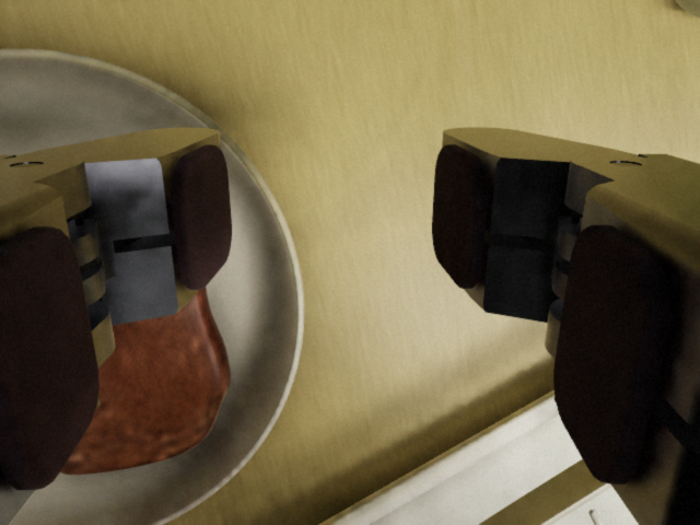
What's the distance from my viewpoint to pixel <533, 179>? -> approx. 105 mm
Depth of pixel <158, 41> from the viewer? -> approx. 253 mm
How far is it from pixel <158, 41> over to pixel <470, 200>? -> approx. 199 mm
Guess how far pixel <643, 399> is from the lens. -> approx. 60 mm
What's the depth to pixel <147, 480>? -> approx. 274 mm
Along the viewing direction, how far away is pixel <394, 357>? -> approx. 292 mm
